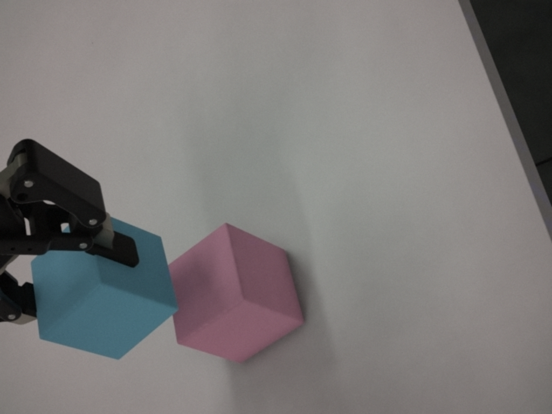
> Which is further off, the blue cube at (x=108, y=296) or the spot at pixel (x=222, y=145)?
The spot at pixel (x=222, y=145)
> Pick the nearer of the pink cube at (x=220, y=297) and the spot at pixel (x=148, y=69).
The pink cube at (x=220, y=297)
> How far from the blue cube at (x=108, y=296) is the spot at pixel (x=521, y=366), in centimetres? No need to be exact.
23 cm
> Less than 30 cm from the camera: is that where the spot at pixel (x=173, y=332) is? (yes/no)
No
